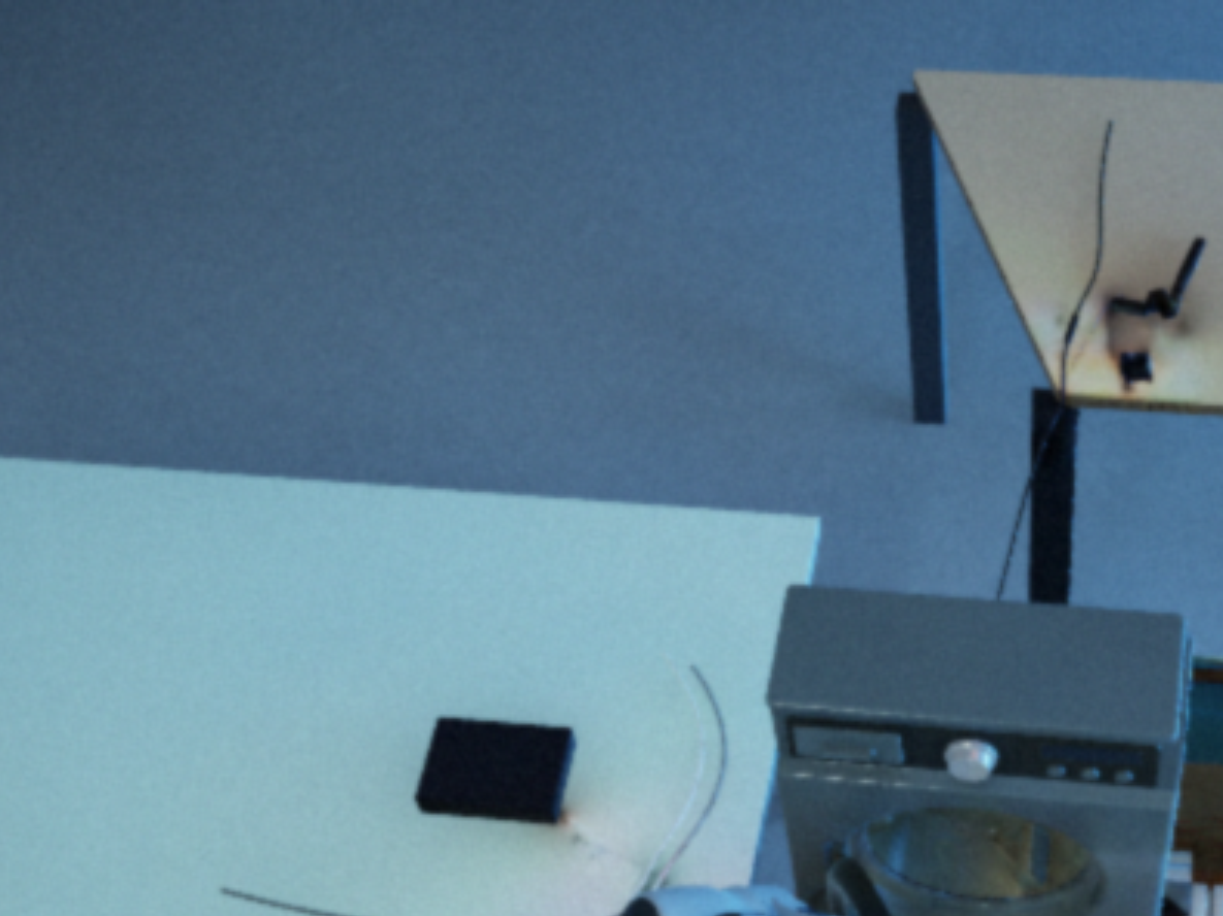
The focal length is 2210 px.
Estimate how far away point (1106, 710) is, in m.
2.041
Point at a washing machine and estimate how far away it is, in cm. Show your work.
Pixel: (1122, 738)
Edge pixels: (777, 758), (1179, 795)
Apparent size = sqrt((1179 - 777)**2 + (795 - 758)**2) = 404 px
Actual size ~ 38.7 cm
Distance from the camera = focal length * actual size / apparent size = 2210 * 38.7 / 404 = 211.7 cm
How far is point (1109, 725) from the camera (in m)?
2.031
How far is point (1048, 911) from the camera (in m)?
2.351
